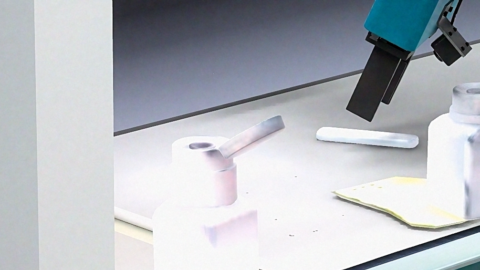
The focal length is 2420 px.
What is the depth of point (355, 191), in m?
1.910
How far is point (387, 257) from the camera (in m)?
1.785
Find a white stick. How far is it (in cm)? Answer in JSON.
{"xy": [373, 140], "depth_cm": 204.3}
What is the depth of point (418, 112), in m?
2.143
